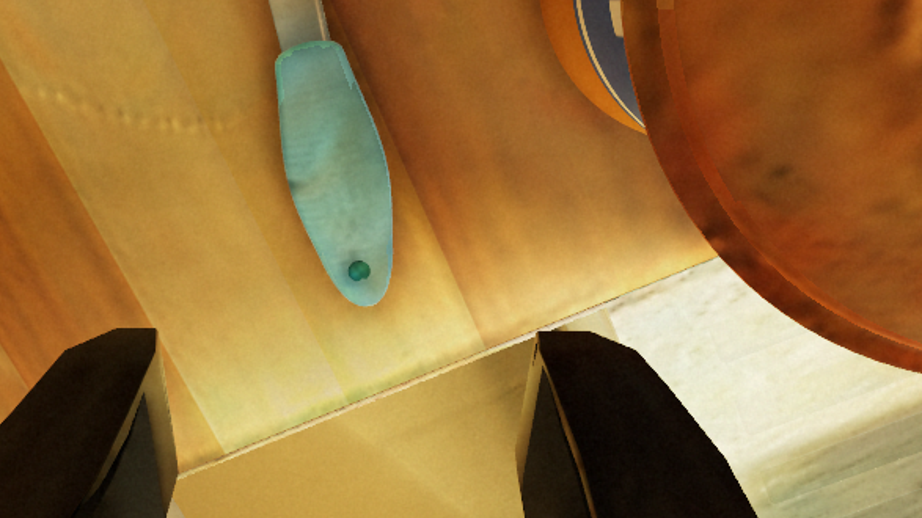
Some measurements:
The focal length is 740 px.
Determine the axial distance between the fingertips and the ladle at <349, 211>. Answer in cm. A rough figure will do. Number only.
4

Distance, please: fingertips to point <220, 126>. Answer in cm. A rough figure will do. Number only.
6

how much further forward from fingertips to point <275, 346>
Answer in cm. A rough figure will do. Number only.
4

